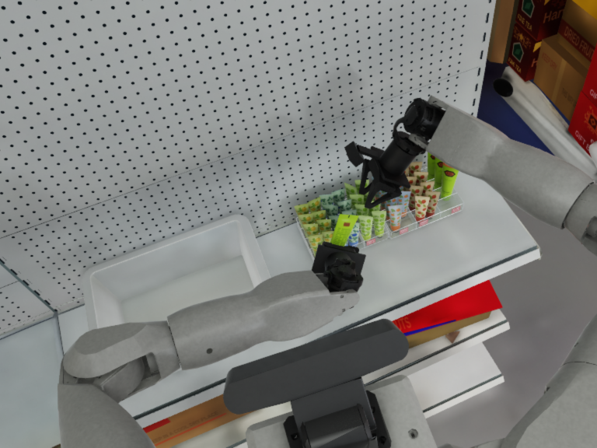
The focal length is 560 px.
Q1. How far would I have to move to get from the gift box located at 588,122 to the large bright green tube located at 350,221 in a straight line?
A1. about 1.86m

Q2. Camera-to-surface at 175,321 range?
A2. about 0.94m

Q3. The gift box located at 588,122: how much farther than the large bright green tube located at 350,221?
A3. about 1.32m

